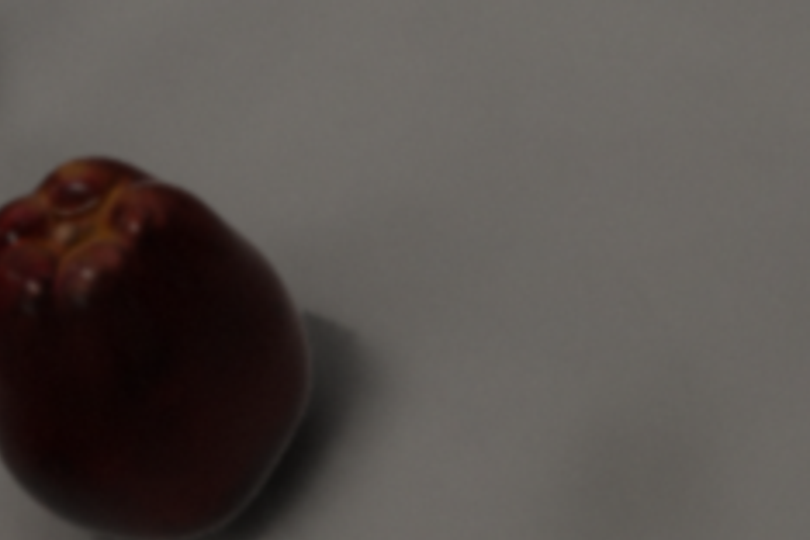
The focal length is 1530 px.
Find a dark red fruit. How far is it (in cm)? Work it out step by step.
Location: (91, 275)
Edges: (7, 472), (243, 235)
Size in pixels = √((243 - 7)² + (472 - 235)²) = 334 px
Actual size ≈ 7.2 cm
Distance from the camera = focal length × actual size / size in pixels = 1530 × 7.2 / 334 = 33.0 cm
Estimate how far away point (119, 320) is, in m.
0.30
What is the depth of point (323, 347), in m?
0.38
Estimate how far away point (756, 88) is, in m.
0.40
